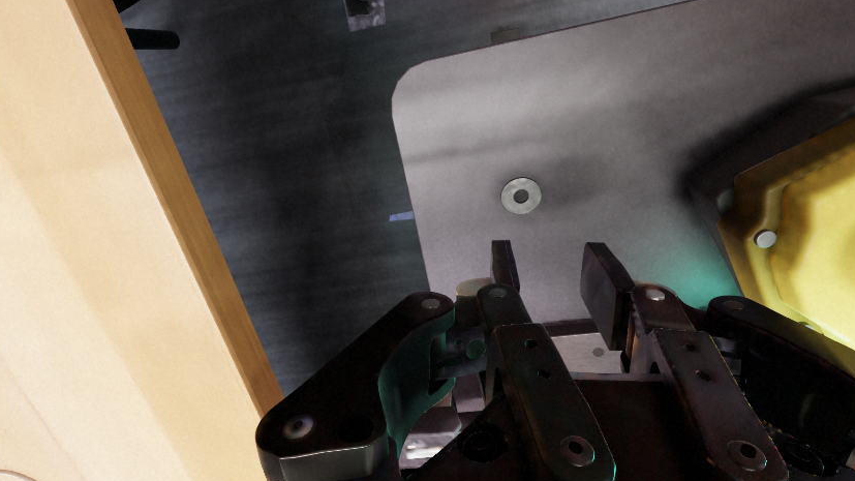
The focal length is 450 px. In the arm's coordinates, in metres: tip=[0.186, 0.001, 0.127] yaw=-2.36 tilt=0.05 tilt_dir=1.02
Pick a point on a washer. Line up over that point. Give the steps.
Washer: at (520, 183)
Going straight down, the gripper lands at: (530, 212)
Offset right in the picture ≈ -0.006 m
Offset up in the picture ≈ 0.016 m
Picture right, in the arm's axes = (cos(yaw), sin(yaw)) = (cos(-2.36), sin(-2.36)) = (-0.710, -0.704)
Picture up, in the arm's axes = (-sin(yaw), cos(yaw)) = (0.704, -0.710)
Move = offset right × picture right + offset up × picture up = -0.006 × (-0.710, -0.704) + 0.016 × (0.704, -0.710) = (0.016, -0.007) m
Goal = tip + move = (0.186, 0.001) + (0.016, -0.007) = (0.202, -0.006) m
Length of the move = √(0.016² + (-0.007)²) = 0.017 m
Lined up already (within 0.02 m)? 0.017 < 0.02, so yes
